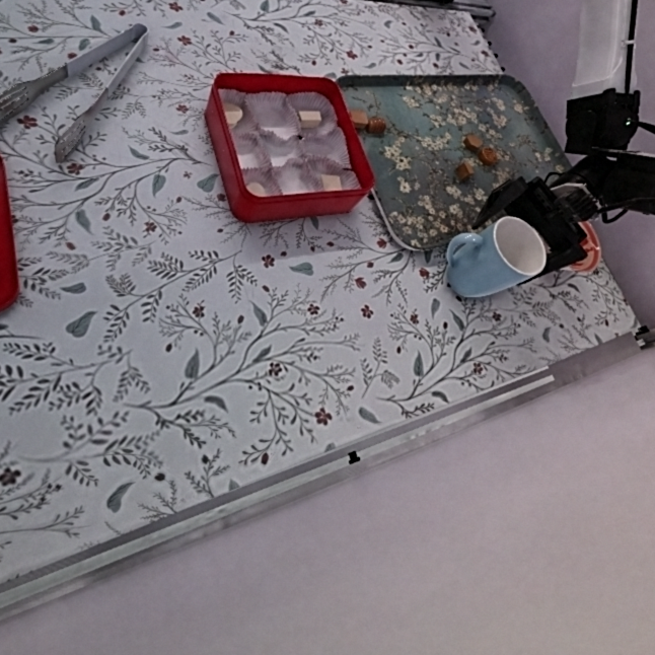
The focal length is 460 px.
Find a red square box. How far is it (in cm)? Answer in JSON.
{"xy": [247, 205], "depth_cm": 54.4}
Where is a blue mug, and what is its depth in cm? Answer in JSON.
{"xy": [474, 264], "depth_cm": 60.0}
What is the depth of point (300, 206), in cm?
58.0
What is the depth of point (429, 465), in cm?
44.3
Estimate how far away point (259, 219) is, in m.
0.58
